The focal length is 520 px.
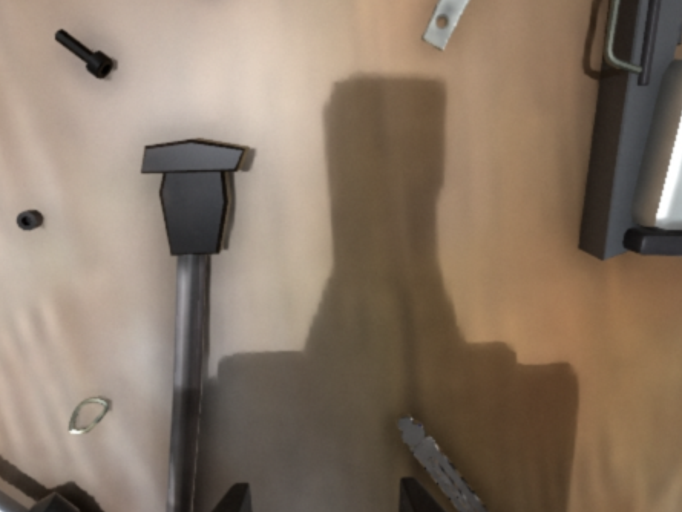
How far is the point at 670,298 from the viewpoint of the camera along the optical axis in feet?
0.459

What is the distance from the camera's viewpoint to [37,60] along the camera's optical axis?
0.374 feet

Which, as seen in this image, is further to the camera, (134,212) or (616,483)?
(616,483)

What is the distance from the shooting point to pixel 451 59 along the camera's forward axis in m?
0.121

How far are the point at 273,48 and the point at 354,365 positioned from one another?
3.20 inches

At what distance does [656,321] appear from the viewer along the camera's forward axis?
141 mm

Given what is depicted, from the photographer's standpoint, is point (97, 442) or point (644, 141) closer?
point (644, 141)

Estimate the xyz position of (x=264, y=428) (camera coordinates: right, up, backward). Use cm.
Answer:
(-2.1, -4.6, -14.0)

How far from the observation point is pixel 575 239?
13.4 centimetres

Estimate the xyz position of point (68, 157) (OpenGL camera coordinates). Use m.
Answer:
(-0.064, 0.023, -0.120)

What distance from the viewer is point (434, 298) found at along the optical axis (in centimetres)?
13.5

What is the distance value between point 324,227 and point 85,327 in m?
0.065

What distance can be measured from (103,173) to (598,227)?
117mm

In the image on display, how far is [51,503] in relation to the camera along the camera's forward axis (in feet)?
0.426

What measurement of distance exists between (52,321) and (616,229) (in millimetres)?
137

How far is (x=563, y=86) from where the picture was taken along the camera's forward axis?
0.409 ft
